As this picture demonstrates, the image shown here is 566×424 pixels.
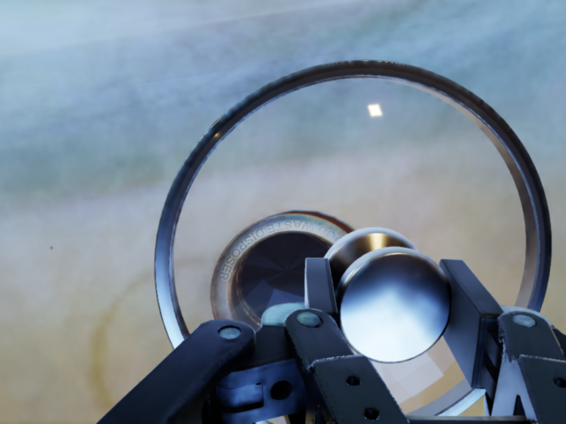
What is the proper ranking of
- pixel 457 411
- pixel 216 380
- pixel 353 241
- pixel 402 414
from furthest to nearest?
1. pixel 457 411
2. pixel 353 241
3. pixel 216 380
4. pixel 402 414

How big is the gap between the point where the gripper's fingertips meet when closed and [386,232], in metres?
0.018

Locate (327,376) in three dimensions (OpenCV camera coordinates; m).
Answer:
(0.008, 0.030, 0.097)

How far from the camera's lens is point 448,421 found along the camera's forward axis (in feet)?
0.314

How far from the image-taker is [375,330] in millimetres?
152

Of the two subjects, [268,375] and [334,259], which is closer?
[268,375]

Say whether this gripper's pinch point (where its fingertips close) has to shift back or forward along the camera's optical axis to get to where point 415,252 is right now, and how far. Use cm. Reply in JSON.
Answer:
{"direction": "back", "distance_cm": 2.1}

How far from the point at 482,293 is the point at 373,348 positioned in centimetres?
3.4

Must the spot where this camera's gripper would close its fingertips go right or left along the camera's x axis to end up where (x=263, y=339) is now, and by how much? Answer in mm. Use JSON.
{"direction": "left", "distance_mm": 36}

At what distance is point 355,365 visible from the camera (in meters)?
0.100

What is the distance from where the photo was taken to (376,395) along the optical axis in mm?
91

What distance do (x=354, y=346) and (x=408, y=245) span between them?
4.0 centimetres

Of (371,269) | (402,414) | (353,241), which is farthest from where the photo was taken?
(353,241)

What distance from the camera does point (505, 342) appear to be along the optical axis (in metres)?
0.116

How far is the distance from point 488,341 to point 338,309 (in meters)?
0.040

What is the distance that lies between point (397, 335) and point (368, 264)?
23 millimetres

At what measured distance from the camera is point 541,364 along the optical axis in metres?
0.101

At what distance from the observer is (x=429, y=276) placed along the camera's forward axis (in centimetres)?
15.2

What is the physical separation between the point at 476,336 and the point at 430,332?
2.1 centimetres

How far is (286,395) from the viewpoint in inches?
4.81

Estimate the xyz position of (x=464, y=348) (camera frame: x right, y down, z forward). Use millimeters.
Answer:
(49, 37, 144)

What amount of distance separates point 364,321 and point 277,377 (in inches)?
1.61

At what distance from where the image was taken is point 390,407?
0.088 metres

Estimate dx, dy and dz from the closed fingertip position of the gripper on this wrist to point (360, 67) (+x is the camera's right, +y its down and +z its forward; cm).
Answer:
(-0.5, -7.3, 0.7)

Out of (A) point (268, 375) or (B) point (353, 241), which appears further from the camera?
(B) point (353, 241)

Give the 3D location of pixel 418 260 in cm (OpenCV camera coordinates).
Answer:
(3.8, 1.4, 15.1)

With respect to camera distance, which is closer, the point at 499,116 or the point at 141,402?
the point at 141,402
